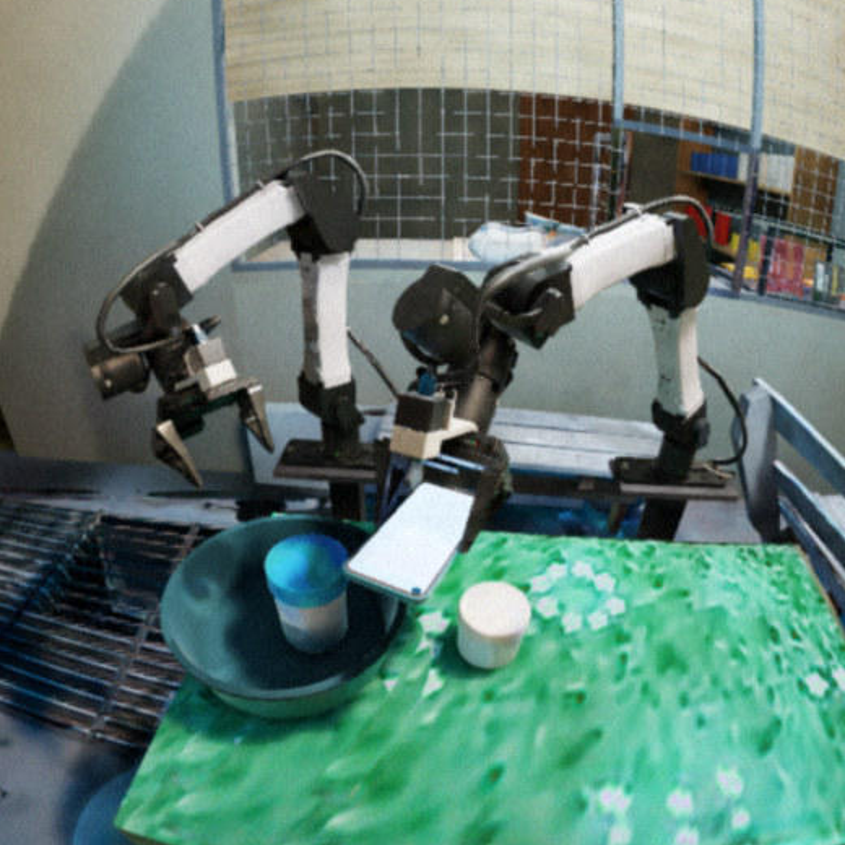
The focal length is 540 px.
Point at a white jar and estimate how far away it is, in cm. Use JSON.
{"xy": [489, 628], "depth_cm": 50.3}
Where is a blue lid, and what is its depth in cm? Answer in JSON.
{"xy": [294, 566], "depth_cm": 52.2}
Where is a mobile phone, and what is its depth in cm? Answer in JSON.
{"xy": [382, 564], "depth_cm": 44.1}
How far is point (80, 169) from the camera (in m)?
1.357
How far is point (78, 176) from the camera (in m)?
1.369
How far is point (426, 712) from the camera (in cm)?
49.5
